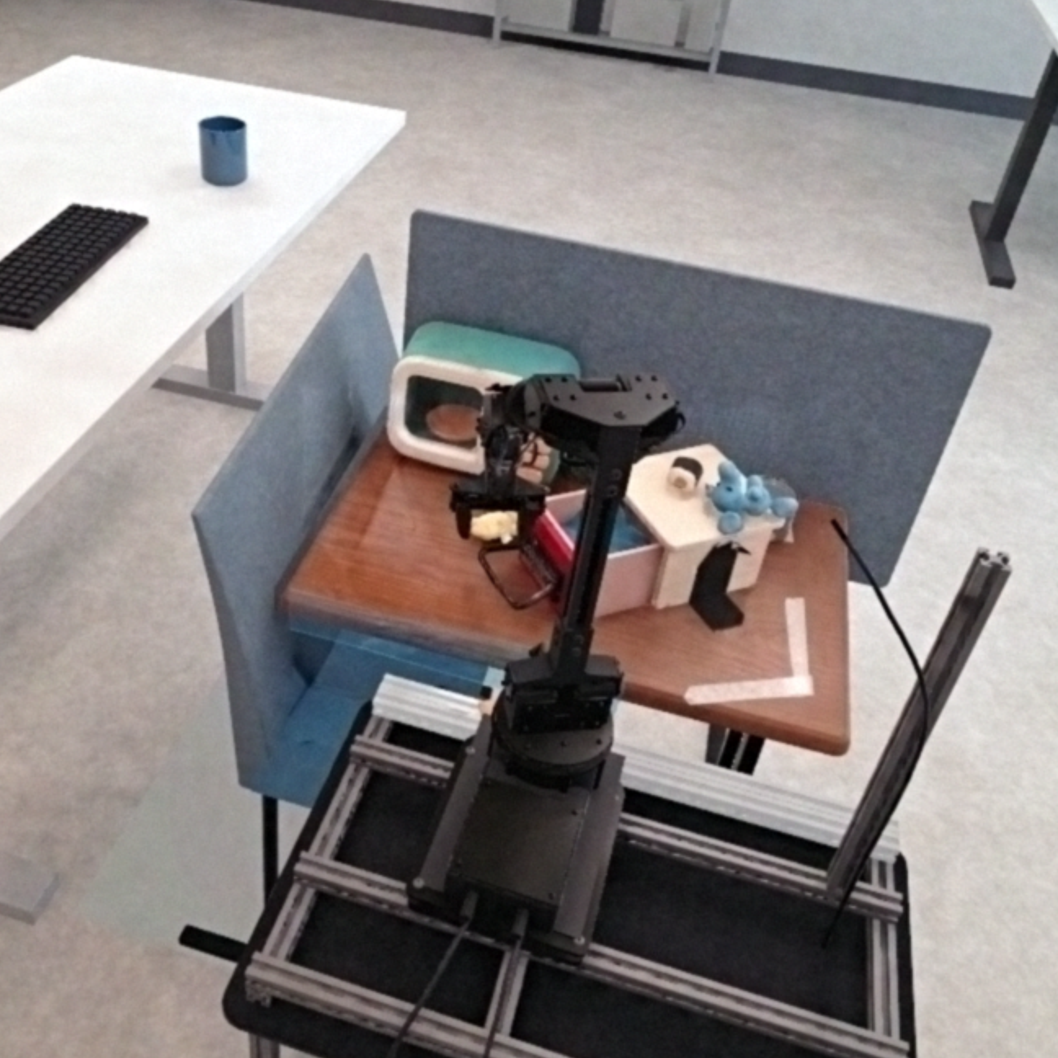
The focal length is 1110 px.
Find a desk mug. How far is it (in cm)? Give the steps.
Location: (226, 157)
Edges: (222, 116), (222, 185)
Size in the image = 185 - 116 = 69 px
Actual size ≈ 12.2 cm
Distance from the camera = focal length · actual size / size in the image = 1110 · 12.2 / 69 = 196.3 cm
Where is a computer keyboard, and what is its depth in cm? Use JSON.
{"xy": [28, 276], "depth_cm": 154.2}
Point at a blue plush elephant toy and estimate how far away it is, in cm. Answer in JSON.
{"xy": [730, 482], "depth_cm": 117.4}
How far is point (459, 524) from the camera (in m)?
1.14
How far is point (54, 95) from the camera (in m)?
2.18
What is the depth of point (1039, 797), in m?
1.86
